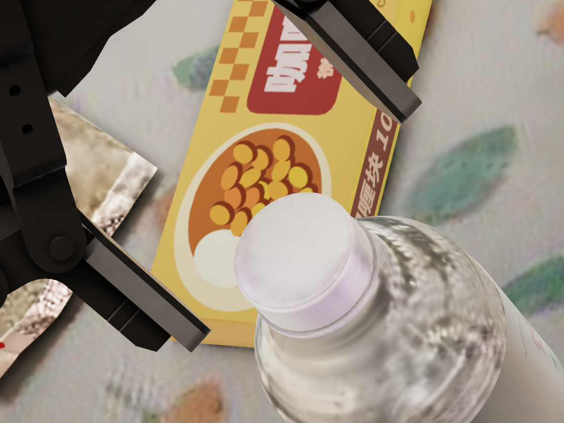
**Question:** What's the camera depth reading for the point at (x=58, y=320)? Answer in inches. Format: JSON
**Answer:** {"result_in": 34.1}

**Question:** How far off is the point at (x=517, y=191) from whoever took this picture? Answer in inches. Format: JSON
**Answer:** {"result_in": 31.8}

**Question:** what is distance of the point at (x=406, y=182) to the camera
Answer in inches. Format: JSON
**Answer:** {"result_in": 32.7}

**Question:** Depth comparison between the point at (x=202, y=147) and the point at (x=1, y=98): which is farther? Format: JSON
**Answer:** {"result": "point at (x=202, y=147)"}

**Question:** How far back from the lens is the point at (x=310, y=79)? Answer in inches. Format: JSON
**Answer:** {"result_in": 32.9}

